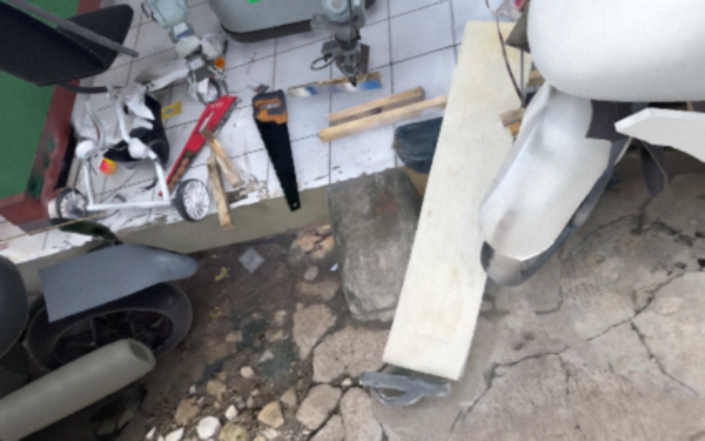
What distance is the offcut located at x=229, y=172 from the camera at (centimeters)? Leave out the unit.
237
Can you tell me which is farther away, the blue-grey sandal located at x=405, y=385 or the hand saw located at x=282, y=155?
hand saw
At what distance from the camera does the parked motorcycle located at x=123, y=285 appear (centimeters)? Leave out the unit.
194
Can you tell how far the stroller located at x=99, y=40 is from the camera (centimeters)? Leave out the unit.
217
